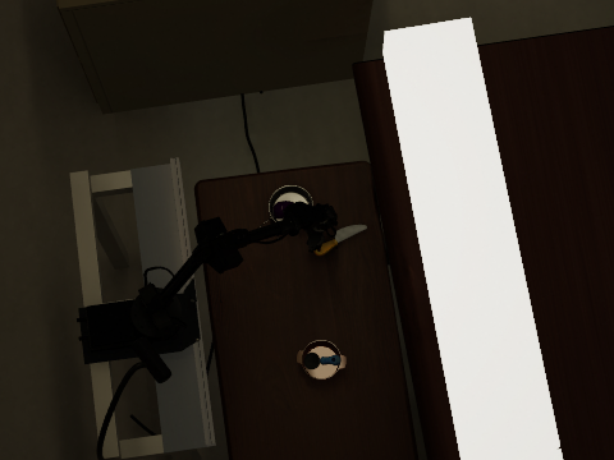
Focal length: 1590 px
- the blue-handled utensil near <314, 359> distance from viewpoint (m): 3.38
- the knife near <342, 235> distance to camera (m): 3.45
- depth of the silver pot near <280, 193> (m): 3.48
